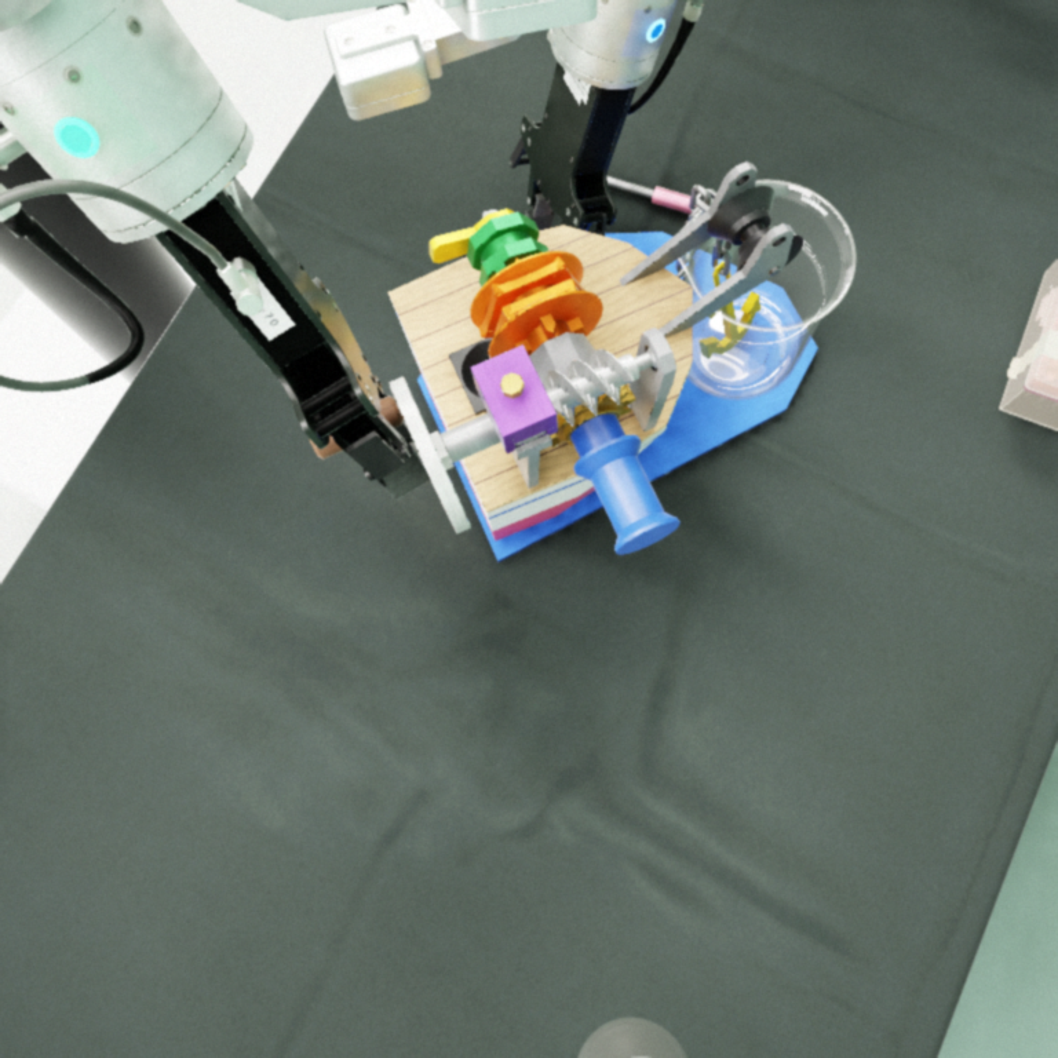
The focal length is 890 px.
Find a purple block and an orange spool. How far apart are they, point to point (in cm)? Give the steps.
Purple block: at (518, 418), depth ≈ 35.9 cm
Orange spool: at (537, 299), depth ≈ 41.4 cm
Offset in the image plane ≈ 6.3 cm
Depth offset = 41.4 - 35.9 = 5.5 cm
Distance = sqrt(offset in the image plane^2 + depth offset^2) = sqrt(6.3^2 + 5.5^2) = 8.4 cm
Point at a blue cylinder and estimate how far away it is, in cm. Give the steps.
Location: (626, 474)
Opposite edges: (589, 420), (651, 543)
Size in the image = sqrt((651 - 589)^2 + (543 - 420)^2) = 138 px
Real size ≈ 6.4 cm
Depth = focal length * real size / size in the image = 890 * 6.4 / 138 = 41.3 cm
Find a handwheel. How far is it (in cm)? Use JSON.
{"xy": [433, 464], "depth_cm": 35.4}
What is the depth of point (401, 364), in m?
0.619
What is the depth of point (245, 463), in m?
0.606
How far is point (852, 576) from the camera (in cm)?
56.6
